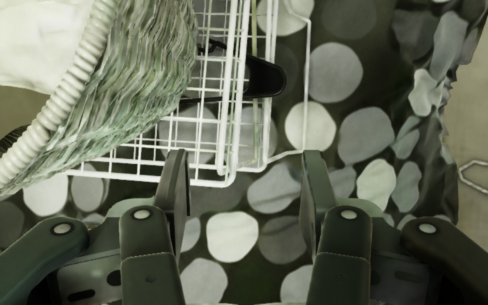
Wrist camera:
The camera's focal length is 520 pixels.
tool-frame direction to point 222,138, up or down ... Down.
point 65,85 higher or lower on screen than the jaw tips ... Higher.
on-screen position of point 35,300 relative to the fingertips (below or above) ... Below.
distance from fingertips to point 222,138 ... 10.6 in.
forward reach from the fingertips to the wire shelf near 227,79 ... 10.5 in.
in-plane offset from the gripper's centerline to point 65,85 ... Left by 2.5 in, up by 1.0 in.
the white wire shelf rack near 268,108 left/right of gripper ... Right.
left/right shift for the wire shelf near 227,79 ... Left by 0.6 in.
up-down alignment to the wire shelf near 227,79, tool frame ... Down by 2.3 in.
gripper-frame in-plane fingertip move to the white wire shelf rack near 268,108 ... Right by 1.1 in, down by 5.9 in.
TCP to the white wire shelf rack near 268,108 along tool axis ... 16.7 in.
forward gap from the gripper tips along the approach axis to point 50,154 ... 2.2 in.
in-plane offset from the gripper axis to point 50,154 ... Left by 3.5 in, down by 0.8 in.
